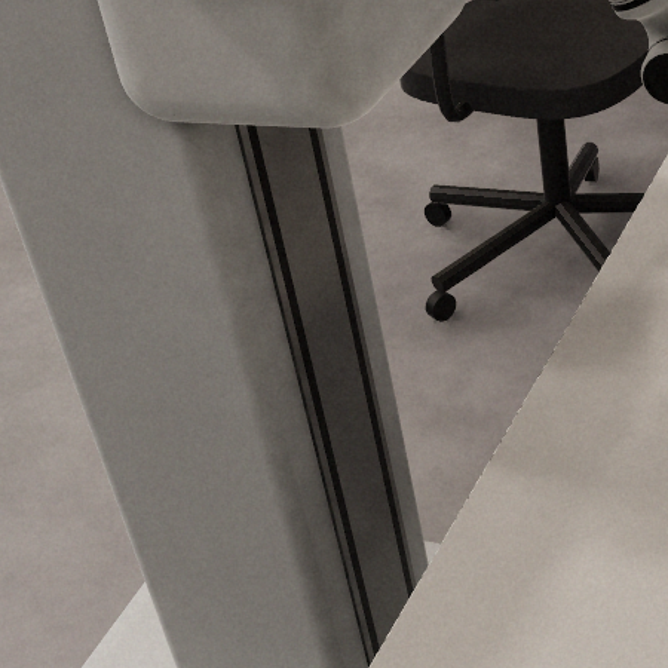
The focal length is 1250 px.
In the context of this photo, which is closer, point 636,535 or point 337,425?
point 636,535

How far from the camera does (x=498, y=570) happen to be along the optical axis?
0.804 meters

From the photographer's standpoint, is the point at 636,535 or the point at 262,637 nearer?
the point at 636,535

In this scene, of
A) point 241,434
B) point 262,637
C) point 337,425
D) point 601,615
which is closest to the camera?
point 601,615

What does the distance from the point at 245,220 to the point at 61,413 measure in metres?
1.525

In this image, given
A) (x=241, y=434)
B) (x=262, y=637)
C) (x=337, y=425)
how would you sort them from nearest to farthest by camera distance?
(x=241, y=434) < (x=337, y=425) < (x=262, y=637)

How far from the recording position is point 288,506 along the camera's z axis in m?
1.030

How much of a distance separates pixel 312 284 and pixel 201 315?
0.356ft

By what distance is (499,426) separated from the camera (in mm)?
2089

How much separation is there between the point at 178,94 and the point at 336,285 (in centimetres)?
29.1

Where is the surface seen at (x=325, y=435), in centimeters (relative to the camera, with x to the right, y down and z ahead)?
(-0.6, 8.4, 105.5)

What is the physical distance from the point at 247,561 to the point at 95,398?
0.189 m

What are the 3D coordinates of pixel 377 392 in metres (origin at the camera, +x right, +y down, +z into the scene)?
(0.041, 0.053, 1.149)

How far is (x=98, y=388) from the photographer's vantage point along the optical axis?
103.5 centimetres

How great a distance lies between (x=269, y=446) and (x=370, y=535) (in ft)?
0.681

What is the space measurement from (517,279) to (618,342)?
1481 millimetres

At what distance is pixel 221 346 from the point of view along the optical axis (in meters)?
0.947

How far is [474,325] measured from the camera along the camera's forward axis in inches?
92.34

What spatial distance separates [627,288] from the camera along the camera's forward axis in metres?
1.038

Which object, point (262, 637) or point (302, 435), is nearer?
point (302, 435)

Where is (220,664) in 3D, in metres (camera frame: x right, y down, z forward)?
(-0.101, 0.301, 1.197)

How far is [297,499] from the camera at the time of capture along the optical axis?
103.1cm

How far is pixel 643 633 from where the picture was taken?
74.0 cm
